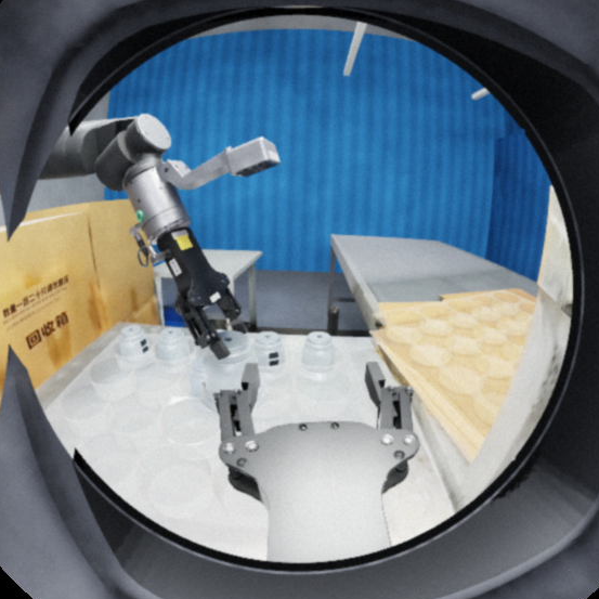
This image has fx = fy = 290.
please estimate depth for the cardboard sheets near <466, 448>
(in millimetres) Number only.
338
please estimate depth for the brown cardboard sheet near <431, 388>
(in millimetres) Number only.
484
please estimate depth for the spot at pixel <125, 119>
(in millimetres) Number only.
276
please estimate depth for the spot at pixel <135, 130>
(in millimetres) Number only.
250
